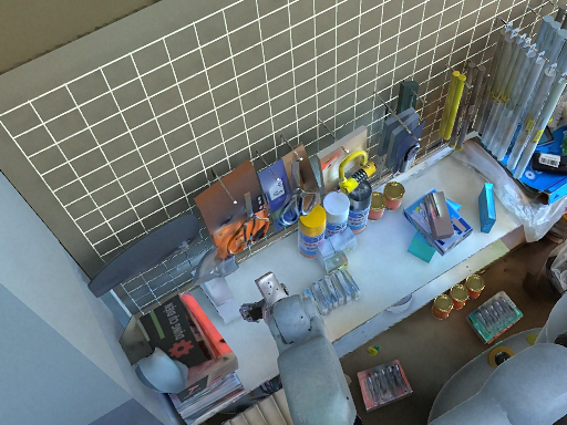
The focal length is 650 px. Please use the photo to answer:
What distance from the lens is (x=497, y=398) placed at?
3.108ft

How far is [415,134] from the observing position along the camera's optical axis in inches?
53.28

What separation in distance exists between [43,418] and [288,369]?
389mm

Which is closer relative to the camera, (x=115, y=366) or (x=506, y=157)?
(x=115, y=366)

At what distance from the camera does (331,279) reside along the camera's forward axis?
63.39 inches

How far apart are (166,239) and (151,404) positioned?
0.32 metres

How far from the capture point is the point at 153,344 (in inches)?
53.12

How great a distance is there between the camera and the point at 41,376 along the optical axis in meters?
0.84

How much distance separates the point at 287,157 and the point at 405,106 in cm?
33.7

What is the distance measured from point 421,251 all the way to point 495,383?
28.07 inches

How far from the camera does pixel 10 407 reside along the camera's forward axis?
86.5cm

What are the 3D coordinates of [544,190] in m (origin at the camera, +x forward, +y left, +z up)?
(1.685, -0.677, 0.056)

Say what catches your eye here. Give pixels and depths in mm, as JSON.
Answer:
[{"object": "green blister card", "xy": [488, 319], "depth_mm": 1930}, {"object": "clear plastic sheet", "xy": [521, 206], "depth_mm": 1697}, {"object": "black red box", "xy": [207, 352], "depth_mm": 1342}, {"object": "yellow tube", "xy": [442, 125], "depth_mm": 1608}]

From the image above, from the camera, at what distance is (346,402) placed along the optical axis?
1023mm

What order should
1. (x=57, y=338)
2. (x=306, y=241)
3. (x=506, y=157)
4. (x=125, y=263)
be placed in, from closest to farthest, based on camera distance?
(x=57, y=338)
(x=125, y=263)
(x=306, y=241)
(x=506, y=157)

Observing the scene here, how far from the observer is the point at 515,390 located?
93.6 centimetres

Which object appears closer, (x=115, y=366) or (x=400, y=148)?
(x=115, y=366)

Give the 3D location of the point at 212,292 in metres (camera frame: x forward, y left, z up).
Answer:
(1.515, 0.167, -0.187)
